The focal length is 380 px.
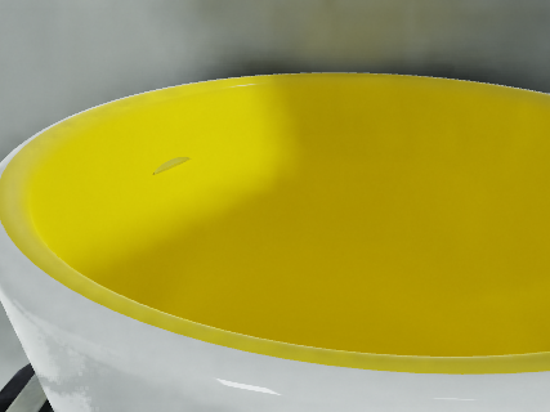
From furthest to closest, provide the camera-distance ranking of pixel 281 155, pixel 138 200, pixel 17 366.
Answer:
1. pixel 17 366
2. pixel 281 155
3. pixel 138 200

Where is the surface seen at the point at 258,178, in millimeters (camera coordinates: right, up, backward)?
(-4, 7, -92)

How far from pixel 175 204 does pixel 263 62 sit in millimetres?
38

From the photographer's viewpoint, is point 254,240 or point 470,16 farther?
point 254,240

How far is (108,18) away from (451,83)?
0.252 ft

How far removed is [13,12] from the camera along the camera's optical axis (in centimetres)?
9.2

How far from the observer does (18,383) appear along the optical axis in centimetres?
6.8

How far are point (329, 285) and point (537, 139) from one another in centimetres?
6.5

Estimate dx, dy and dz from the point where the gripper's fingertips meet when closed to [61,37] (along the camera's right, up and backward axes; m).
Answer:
(-0.060, 0.067, -0.002)

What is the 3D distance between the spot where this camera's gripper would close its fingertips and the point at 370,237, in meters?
0.026

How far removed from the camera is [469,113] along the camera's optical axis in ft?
0.243

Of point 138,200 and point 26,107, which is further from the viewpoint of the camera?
point 26,107

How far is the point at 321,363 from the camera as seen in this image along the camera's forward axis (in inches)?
0.67

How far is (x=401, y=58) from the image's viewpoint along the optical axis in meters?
0.083

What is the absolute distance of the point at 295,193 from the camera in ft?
0.316

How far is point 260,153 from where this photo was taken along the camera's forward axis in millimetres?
89

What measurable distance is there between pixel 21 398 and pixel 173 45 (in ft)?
0.244

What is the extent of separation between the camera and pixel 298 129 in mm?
89

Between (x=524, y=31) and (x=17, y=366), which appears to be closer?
(x=524, y=31)

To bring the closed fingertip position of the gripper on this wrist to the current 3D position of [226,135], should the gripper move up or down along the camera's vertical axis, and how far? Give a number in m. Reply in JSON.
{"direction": "up", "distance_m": 0.042}

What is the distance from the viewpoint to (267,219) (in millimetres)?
98

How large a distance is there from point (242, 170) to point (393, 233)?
0.041 m

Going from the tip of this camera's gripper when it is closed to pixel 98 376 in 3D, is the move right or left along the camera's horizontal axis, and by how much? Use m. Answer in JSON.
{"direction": "left", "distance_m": 0.019}

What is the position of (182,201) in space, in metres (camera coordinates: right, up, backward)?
(-0.019, 0.001, -0.081)

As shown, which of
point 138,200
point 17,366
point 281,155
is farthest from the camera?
point 17,366

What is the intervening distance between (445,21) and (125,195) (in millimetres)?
72

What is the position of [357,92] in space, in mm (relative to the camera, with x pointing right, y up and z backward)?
(18, 25, -84)
